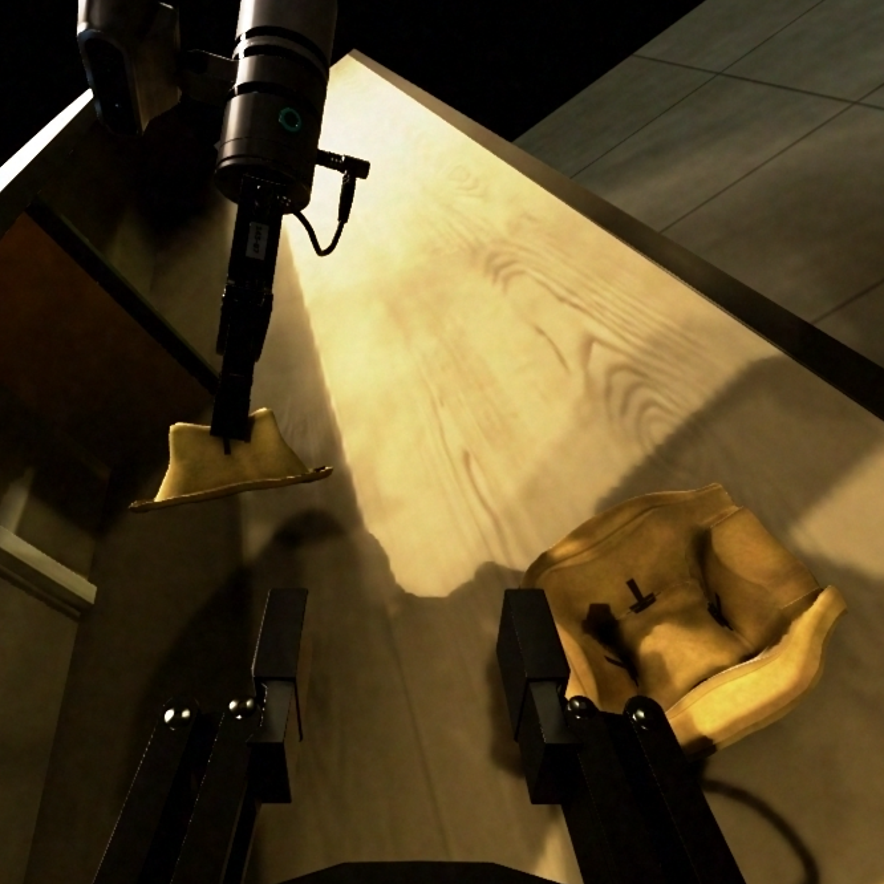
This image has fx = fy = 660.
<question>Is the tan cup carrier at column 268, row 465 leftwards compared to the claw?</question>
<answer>yes</answer>
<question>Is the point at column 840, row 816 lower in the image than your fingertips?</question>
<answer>Yes.</answer>
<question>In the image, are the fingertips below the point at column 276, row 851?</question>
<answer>No.</answer>
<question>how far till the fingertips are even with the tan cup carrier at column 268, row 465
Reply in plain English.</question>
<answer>About 19.7 centimetres along the axis.</answer>
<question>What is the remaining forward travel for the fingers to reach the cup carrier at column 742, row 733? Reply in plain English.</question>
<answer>5.3 centimetres.</answer>
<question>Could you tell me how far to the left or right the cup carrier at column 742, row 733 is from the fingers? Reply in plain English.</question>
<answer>12.4 centimetres right.</answer>
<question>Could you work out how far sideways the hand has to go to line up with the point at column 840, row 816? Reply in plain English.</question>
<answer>16.1 centimetres right, roughly.</answer>
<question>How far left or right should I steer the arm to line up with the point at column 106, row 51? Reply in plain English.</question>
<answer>I'd say 16.1 centimetres left.</answer>
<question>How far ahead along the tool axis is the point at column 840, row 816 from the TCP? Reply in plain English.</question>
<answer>About 3.7 centimetres along the axis.</answer>
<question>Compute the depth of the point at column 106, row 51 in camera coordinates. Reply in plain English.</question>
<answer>Maybe 38.3 centimetres.</answer>
